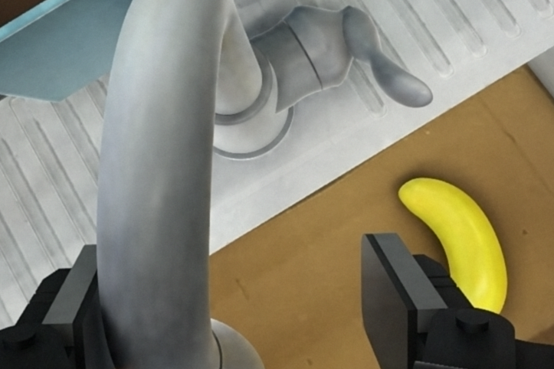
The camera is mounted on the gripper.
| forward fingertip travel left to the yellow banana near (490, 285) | 0.203 meters |
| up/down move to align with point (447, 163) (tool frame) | down by 0.047 meters |
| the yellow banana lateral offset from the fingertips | right by 0.133 meters |
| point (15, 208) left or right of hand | left |
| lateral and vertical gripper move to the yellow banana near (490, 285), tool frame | right by 0.133 meters; down by 0.095 meters |
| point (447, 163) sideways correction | right by 0.128 meters |
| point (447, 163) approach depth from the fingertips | 0.265 meters |
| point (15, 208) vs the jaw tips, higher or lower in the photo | higher |
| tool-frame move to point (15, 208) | left by 0.104 meters; down by 0.047 meters; forward by 0.185 meters |
